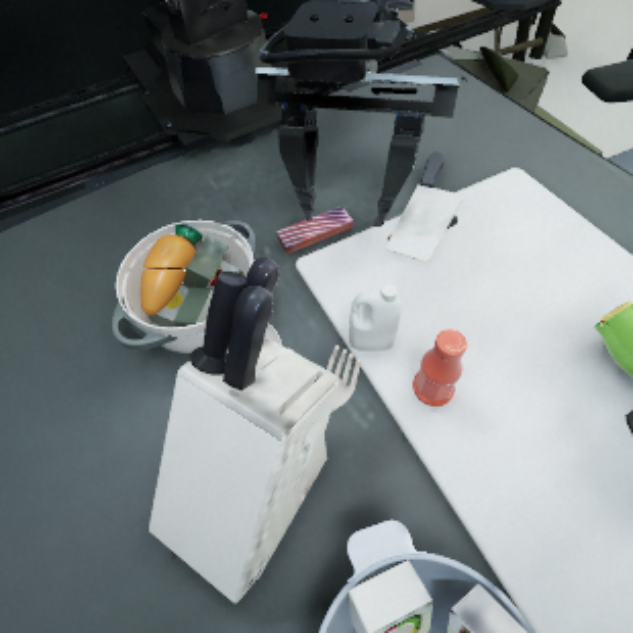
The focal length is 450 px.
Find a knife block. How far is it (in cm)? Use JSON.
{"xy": [201, 493], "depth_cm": 25.4}
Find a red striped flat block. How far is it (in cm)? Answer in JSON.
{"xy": [329, 227], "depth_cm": 46.0}
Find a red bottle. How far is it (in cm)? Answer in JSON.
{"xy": [452, 346], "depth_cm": 29.4}
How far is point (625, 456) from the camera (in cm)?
31.6
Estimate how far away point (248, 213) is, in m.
0.50
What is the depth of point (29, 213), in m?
0.53
